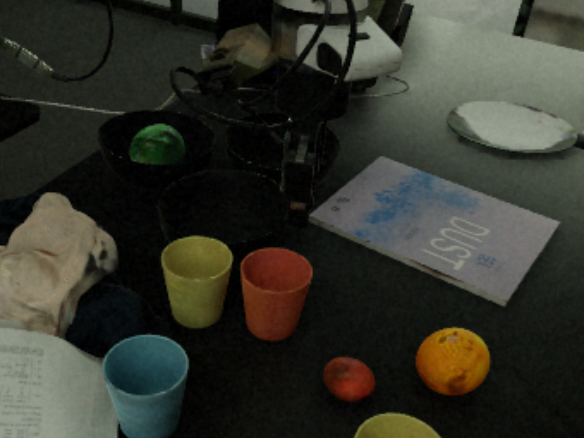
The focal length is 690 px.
Who is nearer to the camera, the orange cup at pixel x=273, y=279 or point x=392, y=231?
The orange cup at pixel x=273, y=279.
The white plate at pixel x=509, y=119 closer than point x=275, y=366?
No.
Which is nearer to us in this shot, point x=541, y=47 or point x=275, y=18?
Point x=275, y=18.
How far from the camera would you say point x=519, y=282 is, in metres?
0.877 m.
Check: point x=529, y=306 nearer than 0.4 m to camera?
No.
Could you work out the distance between the orange cup at pixel x=273, y=279 and the white plate at pixel x=509, y=119, in metres?
0.675 m.
Depth of point x=521, y=291 from the viewer, in metres?
0.881 m.
